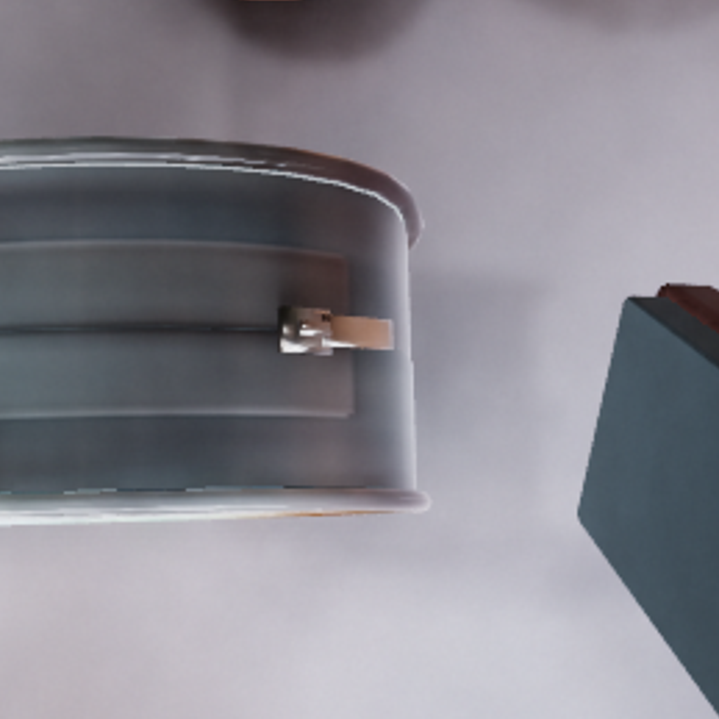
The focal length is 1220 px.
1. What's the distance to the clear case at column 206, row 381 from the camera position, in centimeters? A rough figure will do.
Roughly 20 cm
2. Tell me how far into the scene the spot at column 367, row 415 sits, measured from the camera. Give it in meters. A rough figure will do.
Roughly 0.22 m
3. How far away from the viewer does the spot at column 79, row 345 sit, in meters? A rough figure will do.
Roughly 0.20 m
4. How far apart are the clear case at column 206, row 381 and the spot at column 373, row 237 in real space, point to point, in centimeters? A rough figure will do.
Roughly 5 cm
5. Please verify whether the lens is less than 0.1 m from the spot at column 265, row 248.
Nope
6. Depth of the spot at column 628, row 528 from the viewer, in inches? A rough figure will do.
Roughly 4 in
